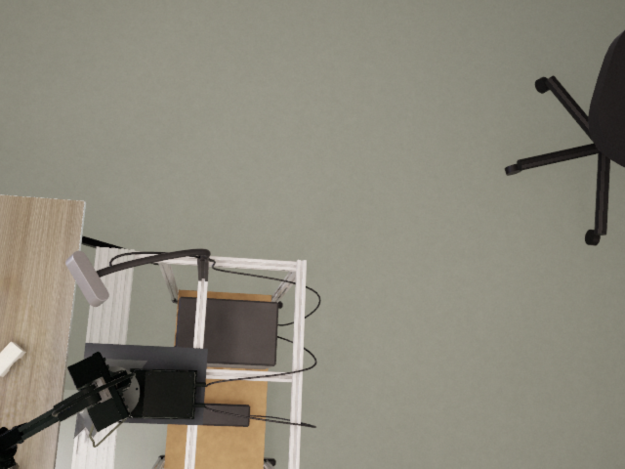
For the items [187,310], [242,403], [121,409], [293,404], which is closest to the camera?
[121,409]

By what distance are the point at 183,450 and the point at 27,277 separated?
0.742 m

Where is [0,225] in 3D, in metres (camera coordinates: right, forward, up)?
(-0.650, 1.335, 0.019)

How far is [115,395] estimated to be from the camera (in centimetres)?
92.7

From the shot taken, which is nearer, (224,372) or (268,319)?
(224,372)

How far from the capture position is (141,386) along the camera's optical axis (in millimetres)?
1253

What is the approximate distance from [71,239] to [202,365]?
38.2 cm

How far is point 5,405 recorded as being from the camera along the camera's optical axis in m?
1.258

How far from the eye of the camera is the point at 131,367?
4.270 ft

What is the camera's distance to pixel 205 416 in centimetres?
180.1

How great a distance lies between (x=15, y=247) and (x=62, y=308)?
0.163 metres

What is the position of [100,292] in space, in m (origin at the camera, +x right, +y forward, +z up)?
(-0.328, 0.995, -0.090)

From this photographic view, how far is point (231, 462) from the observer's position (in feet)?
5.968

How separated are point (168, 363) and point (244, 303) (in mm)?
346

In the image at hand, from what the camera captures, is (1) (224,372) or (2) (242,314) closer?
(1) (224,372)

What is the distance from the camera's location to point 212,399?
72.82 inches

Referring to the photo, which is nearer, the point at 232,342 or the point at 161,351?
the point at 161,351

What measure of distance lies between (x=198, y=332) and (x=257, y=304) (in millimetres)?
298

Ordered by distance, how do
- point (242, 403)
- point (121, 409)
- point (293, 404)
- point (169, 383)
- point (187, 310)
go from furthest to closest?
1. point (242, 403)
2. point (187, 310)
3. point (293, 404)
4. point (169, 383)
5. point (121, 409)

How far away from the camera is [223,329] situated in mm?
1603

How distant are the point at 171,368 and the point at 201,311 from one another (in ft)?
0.436

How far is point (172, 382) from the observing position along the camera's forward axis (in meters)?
1.261

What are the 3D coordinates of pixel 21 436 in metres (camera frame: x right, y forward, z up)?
(-0.430, 0.950, -0.299)
